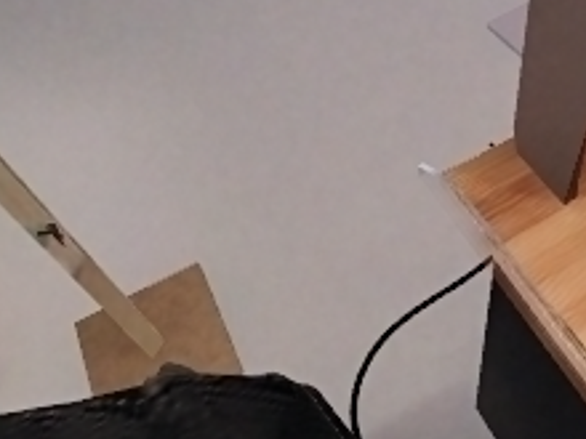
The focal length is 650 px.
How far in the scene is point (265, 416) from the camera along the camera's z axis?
0.31 metres

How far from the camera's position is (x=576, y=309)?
31.5 cm

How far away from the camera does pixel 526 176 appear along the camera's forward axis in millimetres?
358

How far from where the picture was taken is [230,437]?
0.31m
